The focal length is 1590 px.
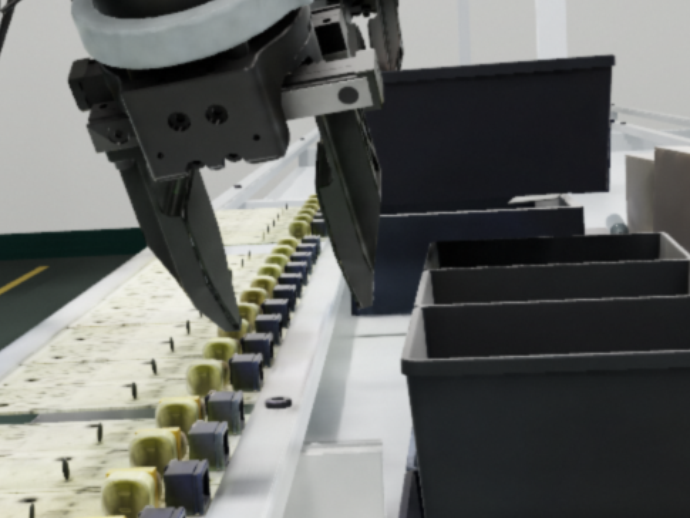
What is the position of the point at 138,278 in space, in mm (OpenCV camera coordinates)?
(-167, 16, 1292)

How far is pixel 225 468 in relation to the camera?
645mm

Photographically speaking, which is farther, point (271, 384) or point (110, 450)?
point (271, 384)

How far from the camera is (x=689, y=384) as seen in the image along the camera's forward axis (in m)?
0.50

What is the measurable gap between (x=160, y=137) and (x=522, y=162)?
1.061 ft

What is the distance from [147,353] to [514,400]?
1.502 feet

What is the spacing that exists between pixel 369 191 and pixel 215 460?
0.23 metres

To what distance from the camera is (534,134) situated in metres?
0.70

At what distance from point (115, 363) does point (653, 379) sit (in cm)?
46.5

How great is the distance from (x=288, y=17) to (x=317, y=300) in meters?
0.69

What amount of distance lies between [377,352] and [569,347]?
0.63 metres

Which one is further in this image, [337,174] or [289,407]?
[289,407]

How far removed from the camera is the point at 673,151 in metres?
1.54

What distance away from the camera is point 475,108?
704mm

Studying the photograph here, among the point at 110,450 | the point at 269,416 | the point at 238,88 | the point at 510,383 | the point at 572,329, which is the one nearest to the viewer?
the point at 238,88

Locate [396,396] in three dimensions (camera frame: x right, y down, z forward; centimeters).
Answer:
(3.5, 9.3, 106.9)

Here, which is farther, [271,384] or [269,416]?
[271,384]

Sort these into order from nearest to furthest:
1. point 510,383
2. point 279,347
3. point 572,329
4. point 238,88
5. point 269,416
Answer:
point 238,88 < point 510,383 < point 572,329 < point 269,416 < point 279,347

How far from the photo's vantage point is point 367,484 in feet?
2.46

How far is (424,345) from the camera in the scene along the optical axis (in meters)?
0.61

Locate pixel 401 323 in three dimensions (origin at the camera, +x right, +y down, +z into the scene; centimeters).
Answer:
(4.9, 5.6, 137.3)

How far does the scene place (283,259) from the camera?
1.25 metres

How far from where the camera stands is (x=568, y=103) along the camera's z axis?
700 mm
